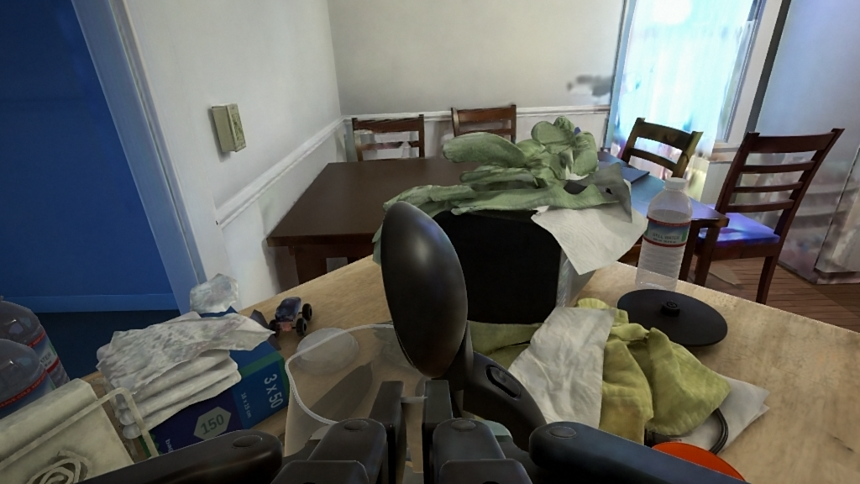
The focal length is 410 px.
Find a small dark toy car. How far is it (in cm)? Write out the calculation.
Position in the image: (289, 308)
Opposite edges: (276, 312), (306, 327)
Size in the image = sqrt((306 - 276)**2 + (327 - 312)**2) = 34 px
True size ~ 5.2 cm
Depth = focal length * true size / size in the image = 410 * 5.2 / 34 = 62.7 cm
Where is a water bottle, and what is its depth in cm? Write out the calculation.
Position in the image: (656, 256)
Opposite edges: (656, 288), (674, 188)
Size in the image = sqrt((674 - 656)**2 + (288 - 188)**2) = 102 px
True size ~ 16.8 cm
Depth = focal length * true size / size in the image = 410 * 16.8 / 102 = 67.5 cm
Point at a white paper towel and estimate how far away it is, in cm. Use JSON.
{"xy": [600, 242], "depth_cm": 50.7}
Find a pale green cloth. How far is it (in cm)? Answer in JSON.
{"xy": [504, 188], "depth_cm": 59.2}
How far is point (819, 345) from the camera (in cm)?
57.6
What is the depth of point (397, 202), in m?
0.262
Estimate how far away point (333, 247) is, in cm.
142.6
